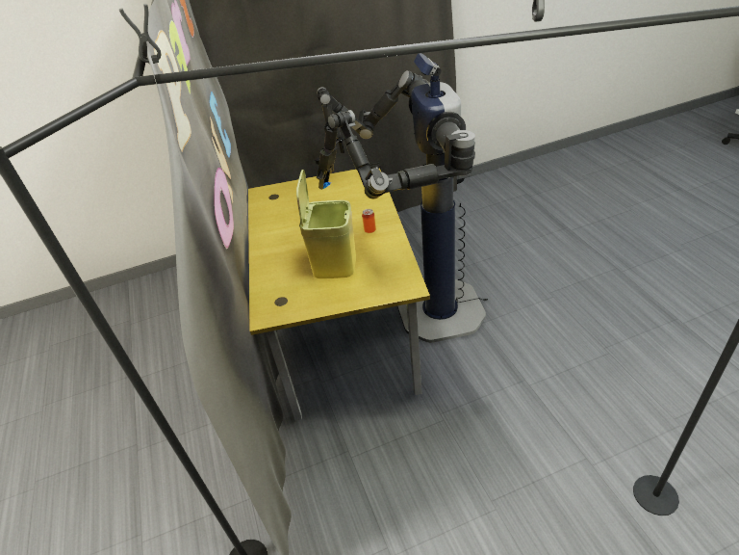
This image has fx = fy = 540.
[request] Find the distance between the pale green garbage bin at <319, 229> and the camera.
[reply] about 7.5 feet
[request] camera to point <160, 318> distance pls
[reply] about 11.5 feet
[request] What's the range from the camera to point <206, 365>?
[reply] about 5.1 feet
